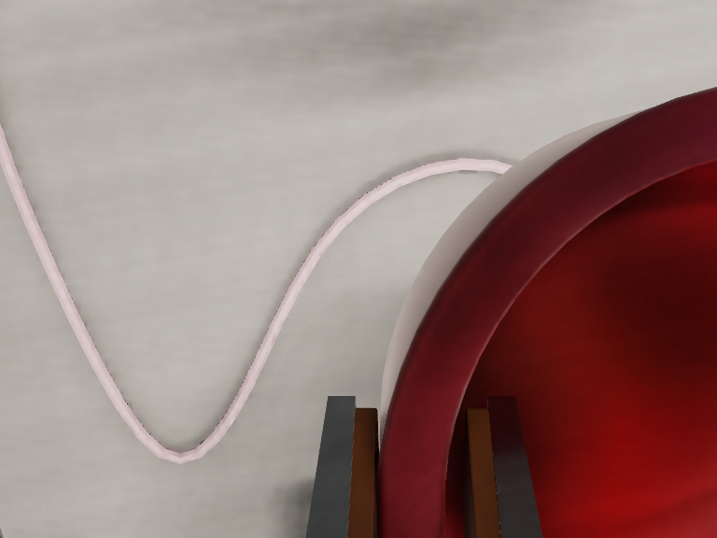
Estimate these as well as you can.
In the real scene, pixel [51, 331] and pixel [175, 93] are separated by 2.8 inches, point to point.
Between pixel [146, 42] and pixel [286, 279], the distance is 2.8 inches.
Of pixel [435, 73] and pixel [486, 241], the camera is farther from pixel [435, 73].
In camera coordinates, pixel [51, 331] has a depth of 8.9 inches.
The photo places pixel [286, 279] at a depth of 9.0 inches.
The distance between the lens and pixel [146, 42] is 8.2 inches.
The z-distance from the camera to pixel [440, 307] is 3.8 inches.
